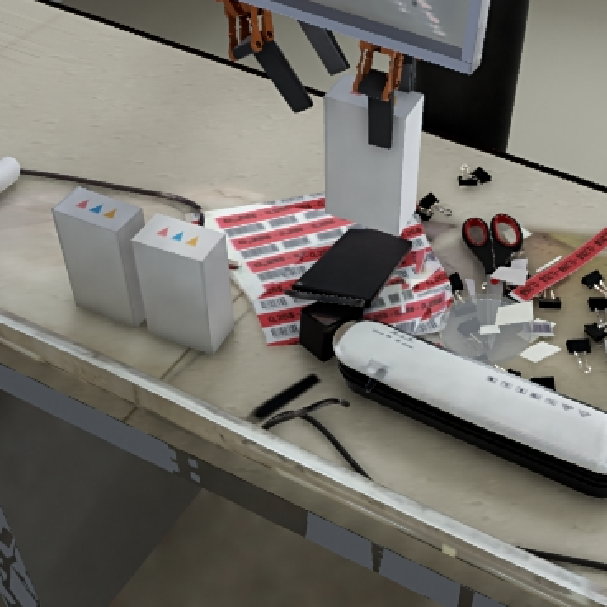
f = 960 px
- Given the toy box at pixel [388, 178] and the spot at [329, 592], return the one farther from the camera. Answer in a sentence.
- The farther one is the spot at [329, 592].
- Given the spot at [165, 269] and the spot at [4, 404], return the one farther from the camera. Answer in a sentence.
- The farther one is the spot at [4, 404].
- Given the spot at [416, 601] and the spot at [531, 510], return the one farther from the camera. Answer in a sentence.
- The farther one is the spot at [416, 601].
- In this image, is the spot at [9, 91] over 3 meters away from the camera?
- nope
- i need the depth for the spot at [101, 111]
In m, please. Tell me briefly.
- Estimated at 1.39 meters.
- What distance is there between the spot at [329, 592] and the spot at [416, 601] in m? Tell me briefly.
- 0.15 meters or so.
- Based on this photo, what's the distance between the spot at [165, 269] and the toy box at pixel [388, 178] in m? Tell me briefly.
- Just about 0.25 meters.
